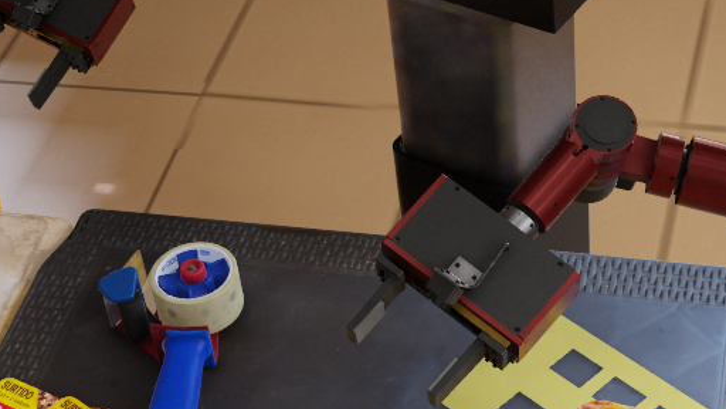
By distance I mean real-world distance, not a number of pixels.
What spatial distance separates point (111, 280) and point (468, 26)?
0.444m

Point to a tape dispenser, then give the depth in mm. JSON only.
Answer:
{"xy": [200, 286], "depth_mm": 1746}

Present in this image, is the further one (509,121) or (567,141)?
(509,121)

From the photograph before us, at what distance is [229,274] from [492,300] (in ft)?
1.326

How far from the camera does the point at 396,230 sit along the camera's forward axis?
1458mm

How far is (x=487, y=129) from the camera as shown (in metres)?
1.778

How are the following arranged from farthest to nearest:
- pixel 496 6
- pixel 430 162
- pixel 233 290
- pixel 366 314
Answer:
1. pixel 430 162
2. pixel 233 290
3. pixel 496 6
4. pixel 366 314

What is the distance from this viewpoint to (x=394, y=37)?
1774 millimetres

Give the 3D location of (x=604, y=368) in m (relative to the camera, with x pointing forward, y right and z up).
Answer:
(1.671, 0.235, -0.159)

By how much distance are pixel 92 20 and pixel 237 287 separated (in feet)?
1.121

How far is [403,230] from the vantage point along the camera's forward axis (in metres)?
1.457

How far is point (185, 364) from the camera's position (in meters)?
1.674

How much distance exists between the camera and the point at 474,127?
1.787 meters

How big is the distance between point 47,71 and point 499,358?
0.674 metres

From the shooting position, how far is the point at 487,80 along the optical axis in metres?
1.732

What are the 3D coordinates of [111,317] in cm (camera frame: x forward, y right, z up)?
(176.8, -26.1, -11.7)

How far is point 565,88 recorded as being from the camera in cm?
183.9

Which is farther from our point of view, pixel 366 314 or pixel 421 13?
pixel 421 13
